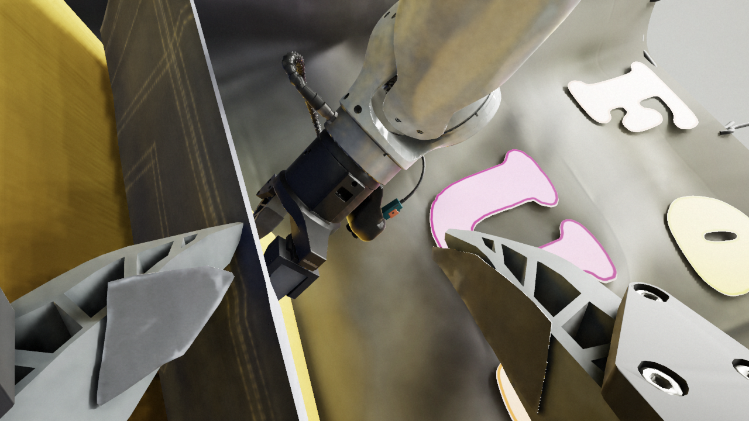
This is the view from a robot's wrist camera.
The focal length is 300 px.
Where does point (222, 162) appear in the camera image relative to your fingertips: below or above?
Above.
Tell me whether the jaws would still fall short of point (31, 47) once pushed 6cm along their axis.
Yes.
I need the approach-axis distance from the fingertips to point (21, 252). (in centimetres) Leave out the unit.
2.4
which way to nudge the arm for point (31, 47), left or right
left
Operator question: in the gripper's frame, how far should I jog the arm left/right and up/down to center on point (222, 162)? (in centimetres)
left: 4.9, then up: 2.9
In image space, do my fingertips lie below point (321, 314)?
No.
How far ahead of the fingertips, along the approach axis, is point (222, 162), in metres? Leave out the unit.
0.020
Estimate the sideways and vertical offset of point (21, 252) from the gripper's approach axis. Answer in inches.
left: 6.0, then down: 0.5
